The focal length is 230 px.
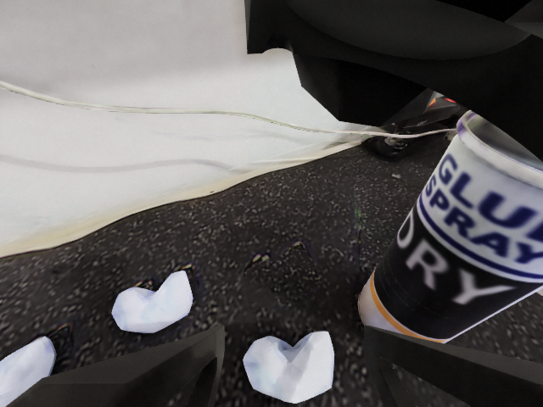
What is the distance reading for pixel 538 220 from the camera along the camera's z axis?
0.064 metres

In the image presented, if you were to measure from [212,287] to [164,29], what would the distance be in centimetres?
22.1

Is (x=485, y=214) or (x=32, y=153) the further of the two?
(x=32, y=153)

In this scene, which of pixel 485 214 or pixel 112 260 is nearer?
pixel 485 214

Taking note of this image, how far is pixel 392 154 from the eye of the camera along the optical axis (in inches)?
12.11

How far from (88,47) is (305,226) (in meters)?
0.235

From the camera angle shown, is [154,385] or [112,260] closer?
[154,385]

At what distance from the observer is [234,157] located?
0.312 m

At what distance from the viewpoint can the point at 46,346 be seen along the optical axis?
14.0 cm

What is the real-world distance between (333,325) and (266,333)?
1.85 inches

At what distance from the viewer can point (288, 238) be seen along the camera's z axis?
21.7cm

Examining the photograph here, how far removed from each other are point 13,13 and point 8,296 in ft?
0.663

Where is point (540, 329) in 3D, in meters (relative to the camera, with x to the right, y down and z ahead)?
(0.187, 0.088, 0.160)

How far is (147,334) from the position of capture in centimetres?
15.8

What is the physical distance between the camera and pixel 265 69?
0.854ft

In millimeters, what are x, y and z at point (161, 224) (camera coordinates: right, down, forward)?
(-110, 21, 229)

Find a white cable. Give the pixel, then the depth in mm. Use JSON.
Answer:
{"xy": [14, 87], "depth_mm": 129}

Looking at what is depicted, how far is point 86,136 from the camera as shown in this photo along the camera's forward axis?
216mm
